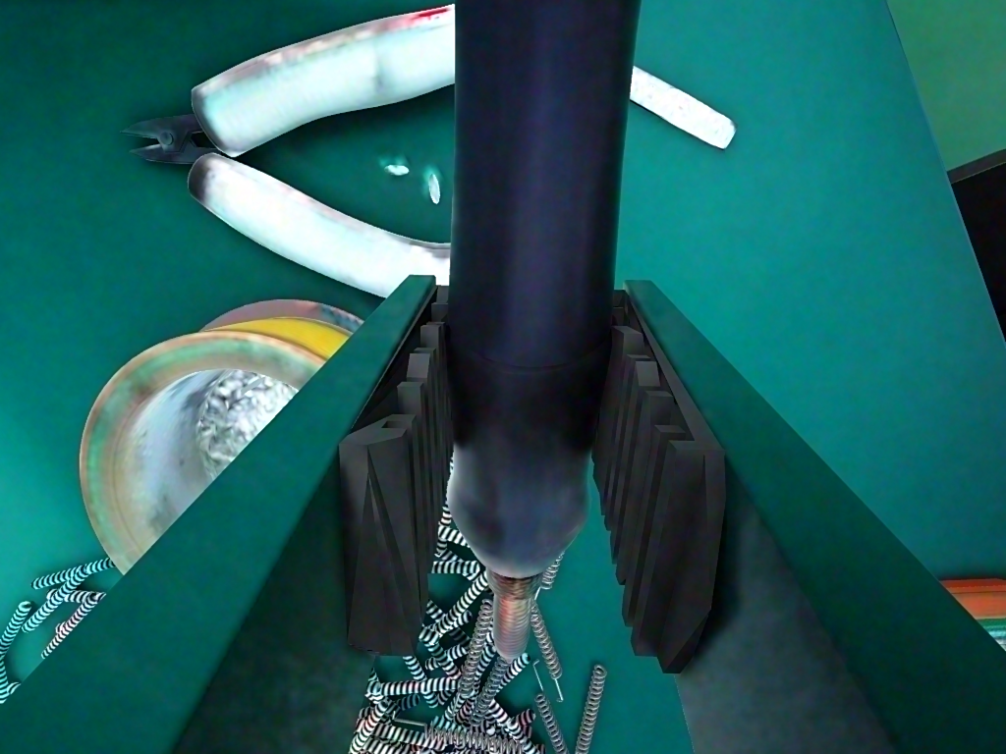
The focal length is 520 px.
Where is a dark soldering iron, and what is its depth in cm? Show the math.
Pixel: (528, 408)
Opposite edges: (446, 326), (611, 333)
Apparent size = sqrt((611 - 446)**2 + (333 - 326)**2) = 165 px
Actual size ~ 2.0 cm
Distance = focal length * actual size / apparent size = 520 * 2.0 / 165 = 6.3 cm
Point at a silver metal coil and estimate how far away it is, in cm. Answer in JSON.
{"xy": [498, 668], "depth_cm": 19.9}
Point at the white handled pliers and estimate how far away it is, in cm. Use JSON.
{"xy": [262, 100], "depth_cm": 15.8}
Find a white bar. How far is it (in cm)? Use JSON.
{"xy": [705, 125], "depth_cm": 16.7}
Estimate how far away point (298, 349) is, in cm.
14.5
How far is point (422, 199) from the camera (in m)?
0.18
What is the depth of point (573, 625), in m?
0.21
